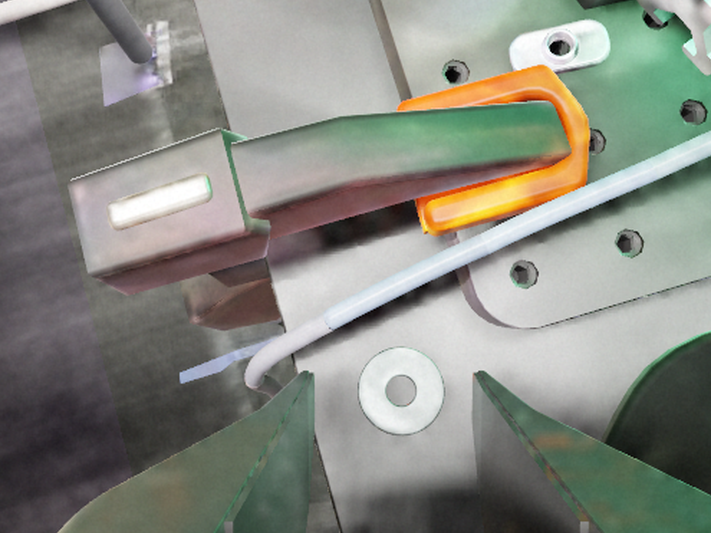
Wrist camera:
Determine whether the small metal fastener at (595, 42) is located at a distance greater than 3 inches from the camera. Yes.
Determine whether the washer at (428, 379) is located at a distance greater than 10 inches from the camera. No.
Determine whether the clamp at (447, 153) is located at a distance greater than 2.6 inches from the camera. Yes.
Determine whether point (361, 319) is located at a distance greater than 10 inches from the camera. No.
Determine whether point (400, 2) is located at a distance greater than 4 inches from the camera. Yes.
Determine whether point (509, 200) is located at a distance greater than 10 inches from the camera. No.
Looking at this photo, what's the depth of point (450, 434) in inches? 6.3
